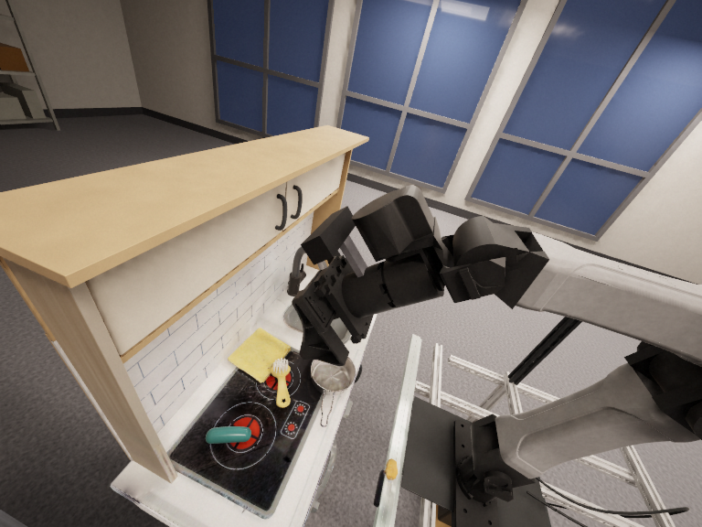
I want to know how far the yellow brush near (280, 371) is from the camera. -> 55.4 cm
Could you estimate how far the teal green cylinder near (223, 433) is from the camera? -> 44.6 cm
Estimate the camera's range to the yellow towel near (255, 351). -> 60.0 cm
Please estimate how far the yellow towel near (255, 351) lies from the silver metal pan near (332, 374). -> 17.9 cm
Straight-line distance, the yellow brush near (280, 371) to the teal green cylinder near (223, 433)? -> 13.9 cm
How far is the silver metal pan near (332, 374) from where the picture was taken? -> 59.8 cm
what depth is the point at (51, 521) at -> 76.0 cm
